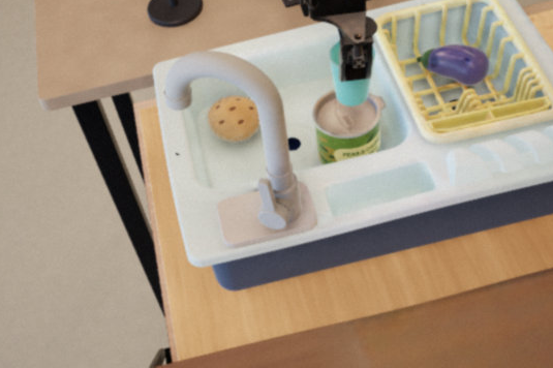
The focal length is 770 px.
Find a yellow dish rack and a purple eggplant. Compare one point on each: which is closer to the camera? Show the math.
Yellow dish rack: at (491, 121), depth: about 70.3 cm
Purple eggplant: at (438, 59), depth: about 79.4 cm
Depths: 70.3 < 79.4
Closer to the camera: yellow dish rack
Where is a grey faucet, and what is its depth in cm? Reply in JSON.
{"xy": [278, 196], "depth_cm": 63.7}
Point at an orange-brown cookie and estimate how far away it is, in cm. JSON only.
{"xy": [228, 116], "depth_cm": 80.1}
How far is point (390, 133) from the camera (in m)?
0.780
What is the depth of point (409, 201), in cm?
66.8
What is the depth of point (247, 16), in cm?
101.4
